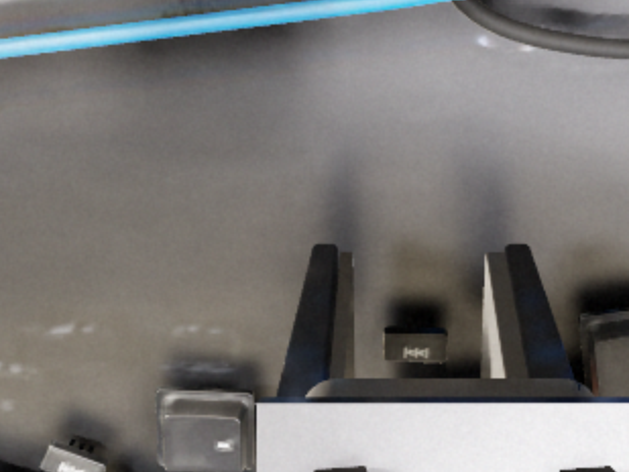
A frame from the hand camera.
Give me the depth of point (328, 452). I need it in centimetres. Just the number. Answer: 7.5
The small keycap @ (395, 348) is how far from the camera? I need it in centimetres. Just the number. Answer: 20.5
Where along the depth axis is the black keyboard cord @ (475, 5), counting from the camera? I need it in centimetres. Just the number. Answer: 16.8
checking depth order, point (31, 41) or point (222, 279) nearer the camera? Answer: point (31, 41)
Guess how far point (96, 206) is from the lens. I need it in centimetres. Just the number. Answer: 20.3
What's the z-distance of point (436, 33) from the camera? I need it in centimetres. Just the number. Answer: 18.5
